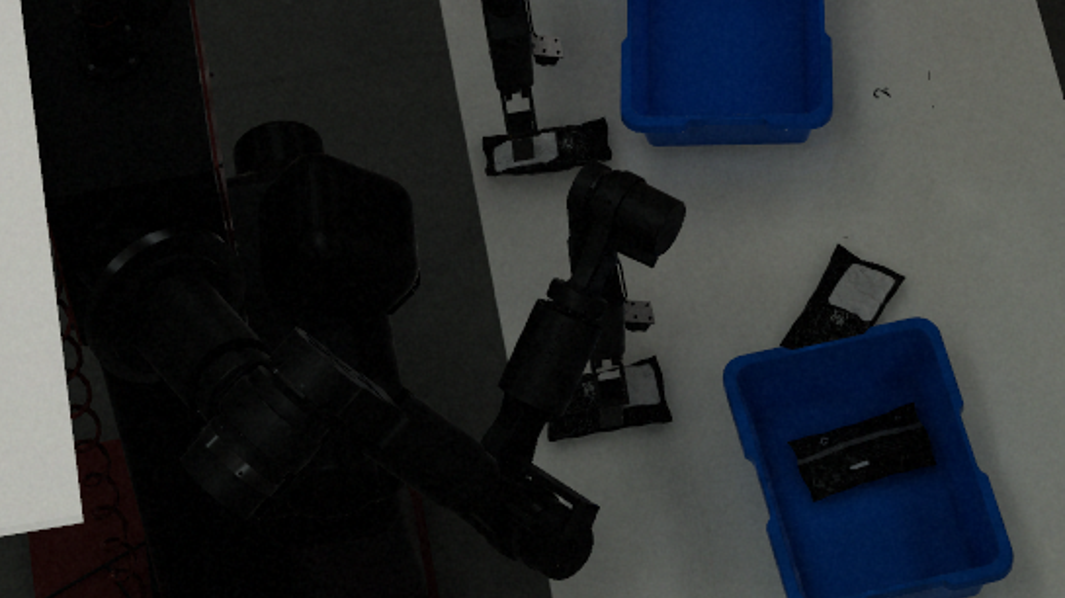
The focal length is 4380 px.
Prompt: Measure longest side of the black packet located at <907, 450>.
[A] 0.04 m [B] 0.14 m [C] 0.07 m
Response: B

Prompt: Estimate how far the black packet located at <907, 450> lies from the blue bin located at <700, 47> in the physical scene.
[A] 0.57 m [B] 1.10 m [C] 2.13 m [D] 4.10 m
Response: A

